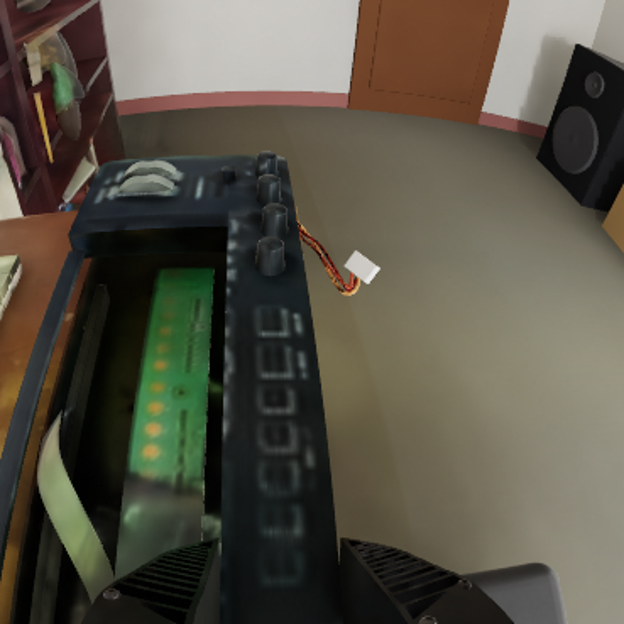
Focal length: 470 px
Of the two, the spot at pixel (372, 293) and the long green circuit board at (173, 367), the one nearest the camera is the long green circuit board at (173, 367).
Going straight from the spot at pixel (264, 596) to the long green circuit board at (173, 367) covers 13.4 centimeters.
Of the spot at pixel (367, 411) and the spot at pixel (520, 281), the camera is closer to the spot at pixel (367, 411).
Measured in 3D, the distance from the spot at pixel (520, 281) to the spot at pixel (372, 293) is 60.8 centimeters.
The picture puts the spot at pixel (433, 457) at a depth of 107.6 centimeters.
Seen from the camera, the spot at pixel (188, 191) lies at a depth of 26.5 centimeters.
